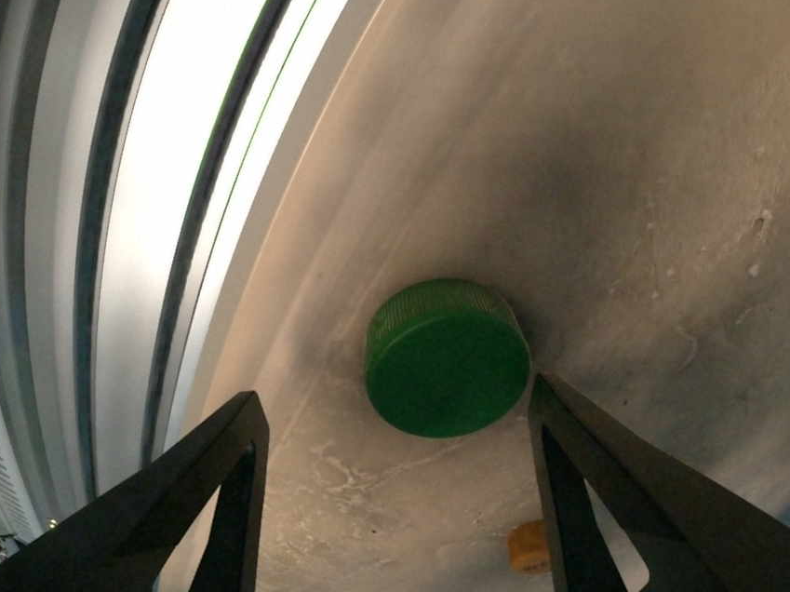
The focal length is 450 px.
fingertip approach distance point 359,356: 1.9 cm
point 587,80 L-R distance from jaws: Right by 3.9 cm
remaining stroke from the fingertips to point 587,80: 1.7 cm
